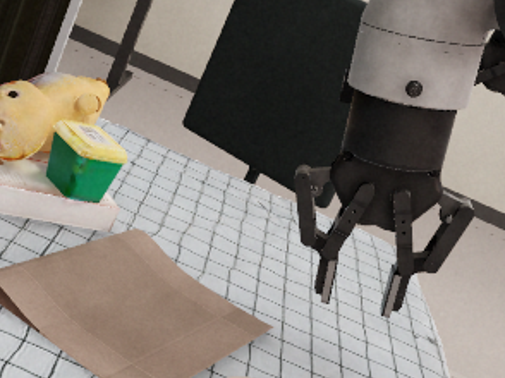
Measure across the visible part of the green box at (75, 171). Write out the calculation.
True size ≈ 8.6 cm
Endpoints: (48, 158), (107, 187)
Apparent size = √((107 − 48)² + (187 − 158)²) = 66 px
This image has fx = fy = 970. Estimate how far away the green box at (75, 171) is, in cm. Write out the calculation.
Distance from the camera = focal length × true size / apparent size = 970 × 8.6 / 66 = 126.4 cm
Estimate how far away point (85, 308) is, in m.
1.025
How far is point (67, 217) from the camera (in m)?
1.200
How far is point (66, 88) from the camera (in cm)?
124.2
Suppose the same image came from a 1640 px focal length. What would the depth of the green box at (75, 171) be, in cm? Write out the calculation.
Distance from the camera = focal length × true size / apparent size = 1640 × 8.6 / 66 = 213.7 cm
